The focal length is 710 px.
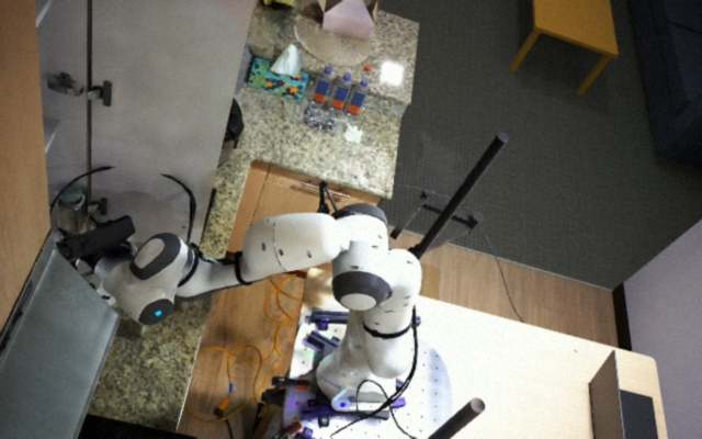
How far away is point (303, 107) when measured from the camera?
2.945 m

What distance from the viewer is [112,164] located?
1468 millimetres

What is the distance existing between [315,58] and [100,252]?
1.712 metres

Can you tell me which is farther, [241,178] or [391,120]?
[391,120]

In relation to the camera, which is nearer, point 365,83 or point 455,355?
point 455,355

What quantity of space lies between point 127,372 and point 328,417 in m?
0.648

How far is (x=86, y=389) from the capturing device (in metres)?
1.230

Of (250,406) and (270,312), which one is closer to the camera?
(250,406)

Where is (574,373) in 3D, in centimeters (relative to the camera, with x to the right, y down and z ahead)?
(69.9, 48.3, 222.7)

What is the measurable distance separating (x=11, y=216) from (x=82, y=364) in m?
0.352

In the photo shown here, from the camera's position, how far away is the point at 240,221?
3.115 metres

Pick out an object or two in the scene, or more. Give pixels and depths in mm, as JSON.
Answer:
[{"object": "tissue box", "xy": [274, 74], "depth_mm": 2868}, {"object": "place mat", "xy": [343, 56], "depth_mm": 2997}, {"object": "water bottle", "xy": [338, 99], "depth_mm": 2905}, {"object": "thin upright panel", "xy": [607, 418], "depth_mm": 2020}]

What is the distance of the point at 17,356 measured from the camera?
46.31 inches

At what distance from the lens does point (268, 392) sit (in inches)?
77.11

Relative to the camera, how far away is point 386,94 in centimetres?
295.0

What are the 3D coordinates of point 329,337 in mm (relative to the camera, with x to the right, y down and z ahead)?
(-61, 338, 2035)

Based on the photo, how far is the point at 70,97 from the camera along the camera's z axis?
4.350 feet

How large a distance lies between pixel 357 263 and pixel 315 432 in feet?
2.385
